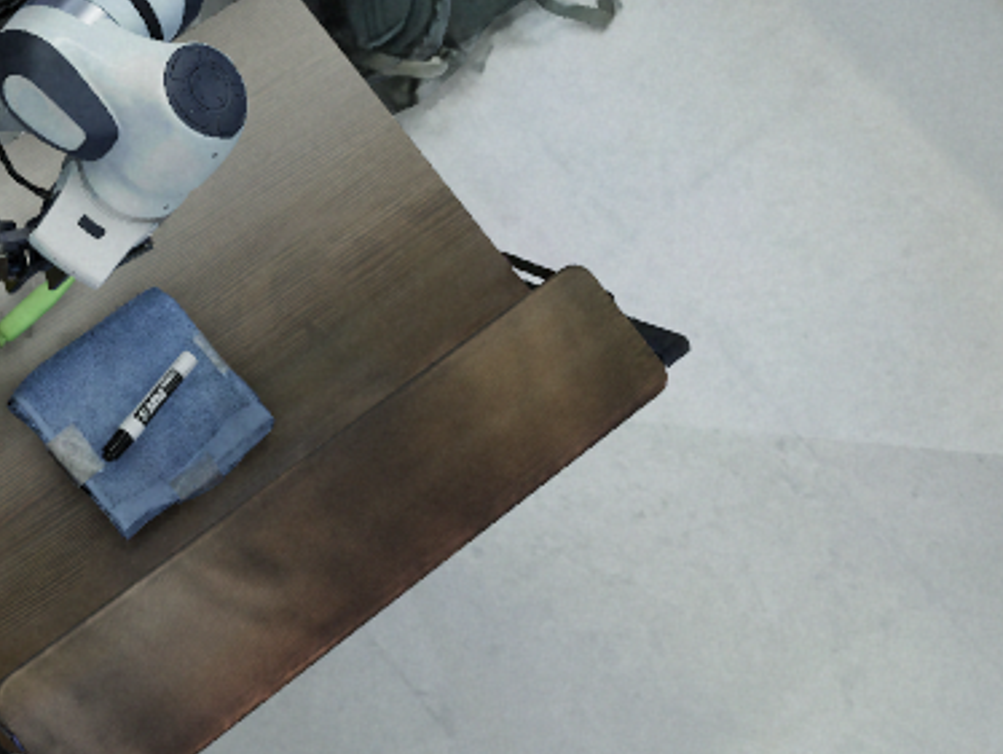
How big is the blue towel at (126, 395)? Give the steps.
Physical size ~ 17.5 cm
Edge pixels: (78, 338), (208, 490)
Size in the image = sqrt((208 - 78)**2 + (490 - 338)**2) = 200 px
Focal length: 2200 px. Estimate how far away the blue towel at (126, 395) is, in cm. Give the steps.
Depth = focal length * physical size / size in the image = 2200 * 17.5 / 200 = 192.5 cm
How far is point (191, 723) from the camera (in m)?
1.748
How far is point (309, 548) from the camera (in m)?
1.813
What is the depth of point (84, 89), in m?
1.540
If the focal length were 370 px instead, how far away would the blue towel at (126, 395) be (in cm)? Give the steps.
Depth = focal length * physical size / size in the image = 370 * 17.5 / 200 = 32.4 cm
